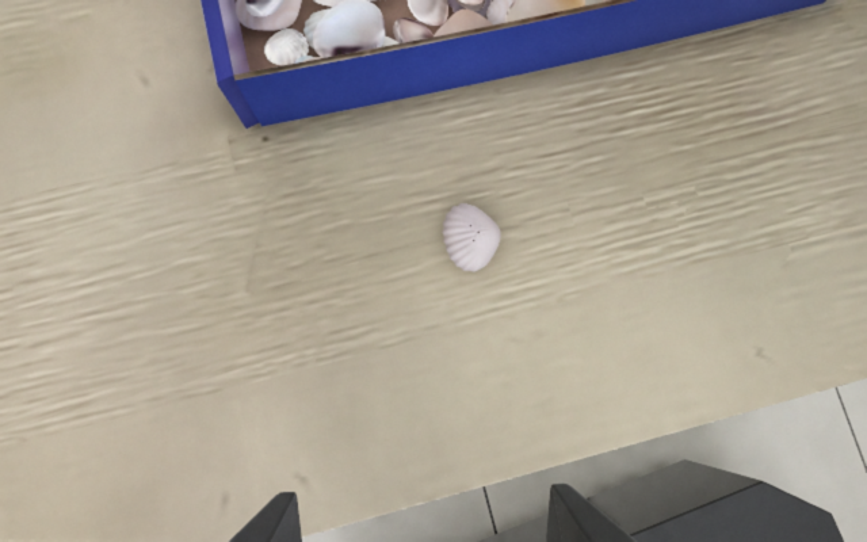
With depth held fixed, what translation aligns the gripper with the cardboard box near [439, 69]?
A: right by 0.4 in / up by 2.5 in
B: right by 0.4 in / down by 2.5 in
A
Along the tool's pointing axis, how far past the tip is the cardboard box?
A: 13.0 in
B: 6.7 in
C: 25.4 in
B
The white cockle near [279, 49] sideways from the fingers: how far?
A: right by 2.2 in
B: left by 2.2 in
B
